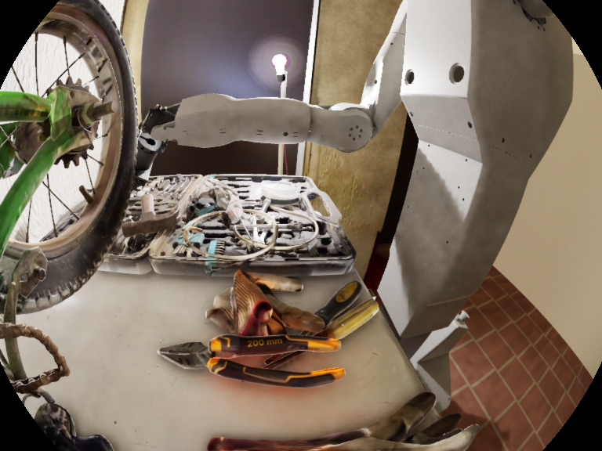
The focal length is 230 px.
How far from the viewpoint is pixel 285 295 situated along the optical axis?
1.071 ft

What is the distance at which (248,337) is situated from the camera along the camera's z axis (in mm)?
218

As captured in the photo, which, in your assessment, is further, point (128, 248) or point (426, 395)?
point (128, 248)

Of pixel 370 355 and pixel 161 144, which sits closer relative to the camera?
pixel 370 355

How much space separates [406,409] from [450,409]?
4.038 feet

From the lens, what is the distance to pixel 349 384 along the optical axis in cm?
20.7

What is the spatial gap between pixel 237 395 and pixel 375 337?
0.186 m

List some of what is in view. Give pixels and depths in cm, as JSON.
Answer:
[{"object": "clear yellow screwdriver", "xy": [349, 322], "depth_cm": 26.1}, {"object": "off-white rag", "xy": [230, 196], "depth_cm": 48.3}, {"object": "cream tube", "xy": [315, 237], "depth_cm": 41.4}]

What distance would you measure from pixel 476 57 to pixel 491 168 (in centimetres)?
15.3

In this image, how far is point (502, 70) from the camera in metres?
0.164

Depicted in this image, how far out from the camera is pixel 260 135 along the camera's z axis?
1.422 feet

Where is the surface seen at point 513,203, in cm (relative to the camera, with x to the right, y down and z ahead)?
(36.5, -3.8, 27.0)

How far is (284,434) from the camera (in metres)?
0.153

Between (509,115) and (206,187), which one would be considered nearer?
(509,115)

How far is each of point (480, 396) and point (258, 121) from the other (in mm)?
1711

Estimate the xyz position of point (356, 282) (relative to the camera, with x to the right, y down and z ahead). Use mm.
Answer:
(82, 85, 326)

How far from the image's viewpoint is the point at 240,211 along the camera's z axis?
45.5cm

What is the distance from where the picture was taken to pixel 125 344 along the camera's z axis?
0.201m
